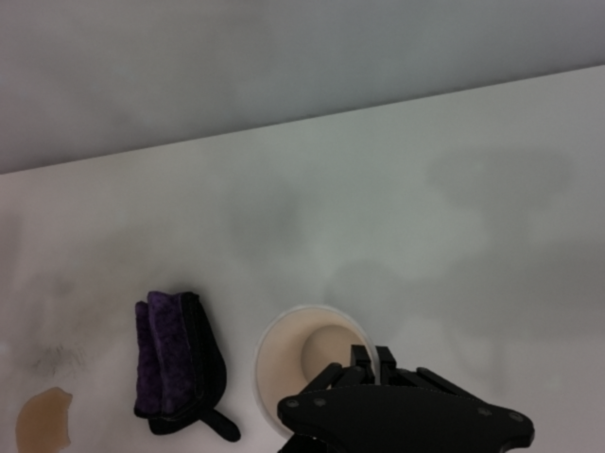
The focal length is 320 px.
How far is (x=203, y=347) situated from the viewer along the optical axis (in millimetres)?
295

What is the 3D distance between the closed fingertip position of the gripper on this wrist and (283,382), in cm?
6.0

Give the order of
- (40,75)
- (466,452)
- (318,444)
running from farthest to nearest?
1. (40,75)
2. (318,444)
3. (466,452)

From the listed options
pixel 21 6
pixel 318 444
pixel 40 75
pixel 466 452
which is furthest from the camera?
pixel 40 75

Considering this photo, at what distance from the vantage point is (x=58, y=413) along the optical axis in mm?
326

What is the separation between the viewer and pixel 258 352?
181mm

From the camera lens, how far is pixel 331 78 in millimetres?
334

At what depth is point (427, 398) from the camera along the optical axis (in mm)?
123

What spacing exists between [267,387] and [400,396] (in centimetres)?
8.9

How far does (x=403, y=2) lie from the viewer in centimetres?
25.9

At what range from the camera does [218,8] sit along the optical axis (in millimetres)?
261

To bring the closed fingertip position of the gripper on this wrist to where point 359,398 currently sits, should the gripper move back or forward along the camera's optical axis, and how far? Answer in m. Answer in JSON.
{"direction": "back", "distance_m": 0.062}

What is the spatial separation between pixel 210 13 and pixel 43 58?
6.89 inches

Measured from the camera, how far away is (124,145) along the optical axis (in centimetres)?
44.0

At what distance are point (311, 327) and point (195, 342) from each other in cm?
11.5

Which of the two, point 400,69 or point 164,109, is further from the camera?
point 164,109

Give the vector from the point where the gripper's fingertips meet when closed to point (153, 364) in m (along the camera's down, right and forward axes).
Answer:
(0.051, -0.175, 0.110)

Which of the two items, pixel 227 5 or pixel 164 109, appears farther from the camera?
pixel 164 109

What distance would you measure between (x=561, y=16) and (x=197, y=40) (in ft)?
1.05

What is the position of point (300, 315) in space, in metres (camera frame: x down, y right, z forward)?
(0.055, -0.001, 0.196)

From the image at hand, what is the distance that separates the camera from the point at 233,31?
0.28m

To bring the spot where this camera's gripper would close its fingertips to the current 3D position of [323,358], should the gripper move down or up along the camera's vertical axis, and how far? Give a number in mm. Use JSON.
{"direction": "down", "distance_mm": 24}

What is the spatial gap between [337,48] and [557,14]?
187 millimetres

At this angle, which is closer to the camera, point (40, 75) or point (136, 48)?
point (136, 48)

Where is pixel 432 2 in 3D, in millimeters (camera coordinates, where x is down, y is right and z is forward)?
(-183, 106, 259)

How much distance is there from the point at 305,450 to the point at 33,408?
373 mm

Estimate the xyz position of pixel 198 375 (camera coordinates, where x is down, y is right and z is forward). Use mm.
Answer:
(128, -89, 273)
